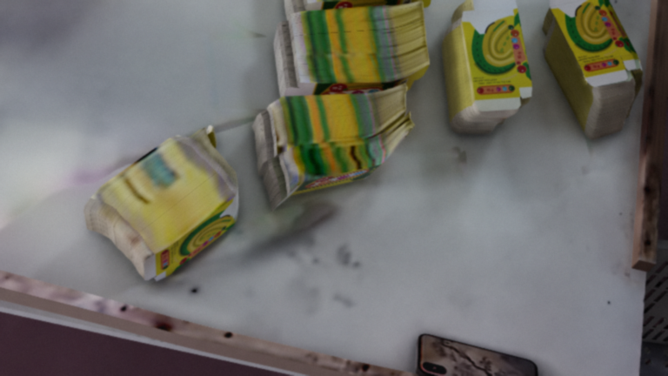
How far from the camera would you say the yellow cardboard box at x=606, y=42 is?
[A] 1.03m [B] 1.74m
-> B
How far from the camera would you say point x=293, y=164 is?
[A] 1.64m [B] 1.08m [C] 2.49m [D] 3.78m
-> A
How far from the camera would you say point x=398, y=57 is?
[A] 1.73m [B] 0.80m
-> A
